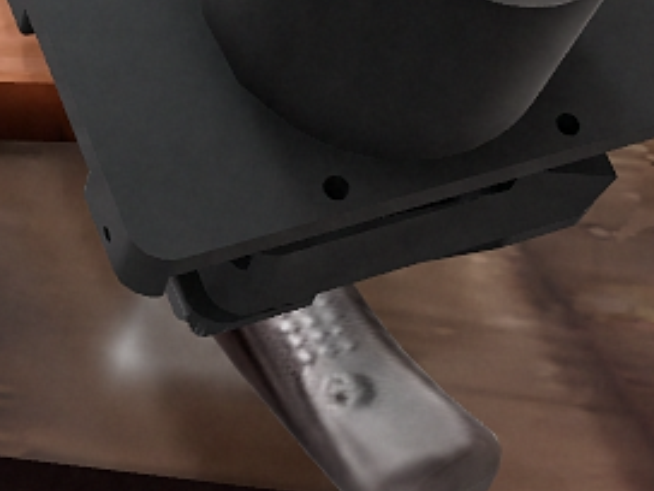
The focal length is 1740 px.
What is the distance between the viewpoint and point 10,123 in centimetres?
46.6

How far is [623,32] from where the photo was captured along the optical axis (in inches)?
10.84

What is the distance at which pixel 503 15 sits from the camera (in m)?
0.221

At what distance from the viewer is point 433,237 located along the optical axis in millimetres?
277

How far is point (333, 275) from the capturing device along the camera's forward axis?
0.891 feet

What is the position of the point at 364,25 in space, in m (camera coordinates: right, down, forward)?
(0.005, -0.029, 0.227)

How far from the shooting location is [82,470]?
38.7cm

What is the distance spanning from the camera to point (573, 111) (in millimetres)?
266

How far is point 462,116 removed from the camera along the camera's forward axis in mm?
245

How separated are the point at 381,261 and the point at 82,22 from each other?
0.060 m

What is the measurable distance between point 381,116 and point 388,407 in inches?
3.12

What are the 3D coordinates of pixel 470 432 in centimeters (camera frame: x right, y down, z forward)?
(2.5, 3.3, 30.5)
